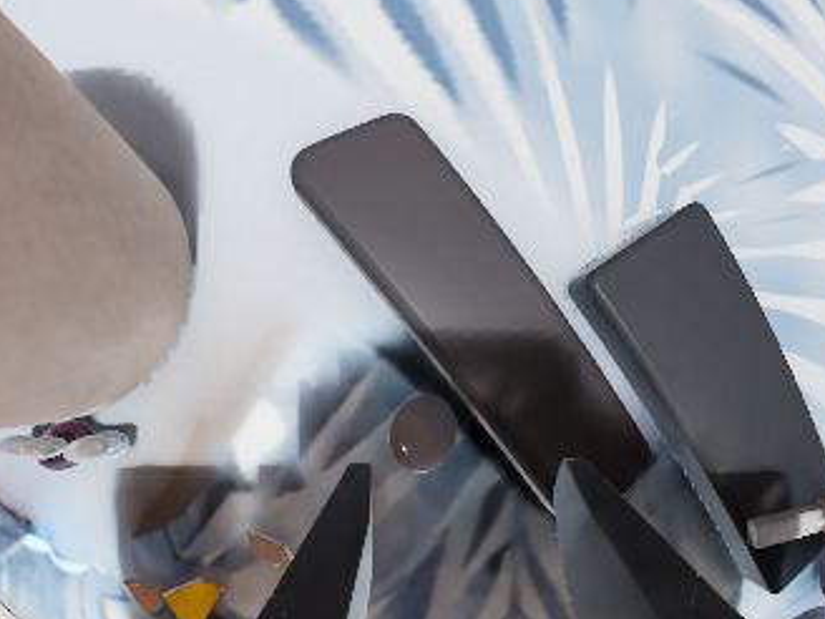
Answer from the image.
would 8 cm of forward travel leave the gripper short of the brownish-grey disc
Answer yes or no.
no
What is the lateral distance, with direction, from the gripper tips to the yellow tile shard seen at (x=189, y=602)?
That's 7.4 cm to the left.
Are the gripper and the brownish-grey disc aligned to within 4.4 cm? Answer yes or no.
yes
After going 8 cm forward, am I still short of the point at (x=733, y=429)? Answer yes or no.
no
Along the direction of approach, how far does the yellow tile shard seen at (x=189, y=602) lie ahead of the tips?
Roughly 1.3 cm.
distance left right from fingers to the point at (x=49, y=381)?
Approximately 8.4 cm to the left.
Teleop check — nudging the hand 2 cm forward, would it still be short of the point at (x=49, y=381)? Answer yes or no.
no
